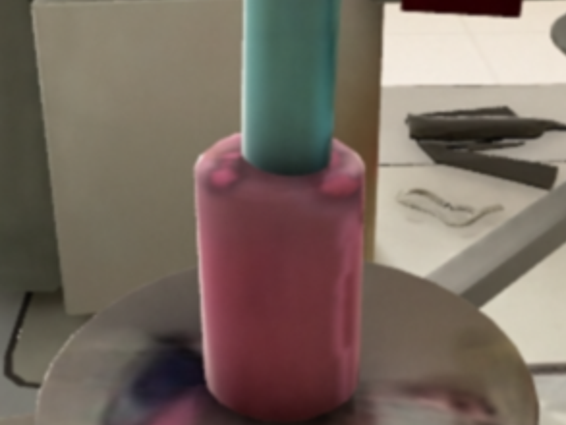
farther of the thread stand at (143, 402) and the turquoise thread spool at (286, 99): thread stand
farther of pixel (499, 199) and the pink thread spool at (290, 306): pixel (499, 199)
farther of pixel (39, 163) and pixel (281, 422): pixel (39, 163)
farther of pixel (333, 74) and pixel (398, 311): pixel (398, 311)
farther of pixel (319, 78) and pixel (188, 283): pixel (188, 283)
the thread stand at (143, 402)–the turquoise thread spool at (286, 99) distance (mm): 87
